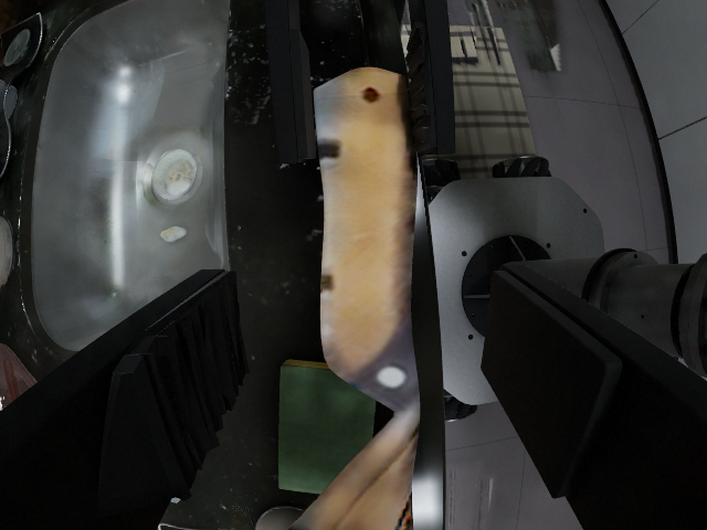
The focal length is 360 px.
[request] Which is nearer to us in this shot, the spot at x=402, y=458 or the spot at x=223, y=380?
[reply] The spot at x=223, y=380.
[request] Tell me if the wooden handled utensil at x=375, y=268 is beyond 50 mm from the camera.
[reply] Yes.
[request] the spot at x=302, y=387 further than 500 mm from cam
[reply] No.
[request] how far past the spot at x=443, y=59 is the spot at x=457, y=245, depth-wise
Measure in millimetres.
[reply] 660 mm.
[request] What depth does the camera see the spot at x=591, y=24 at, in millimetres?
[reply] 1076 mm.
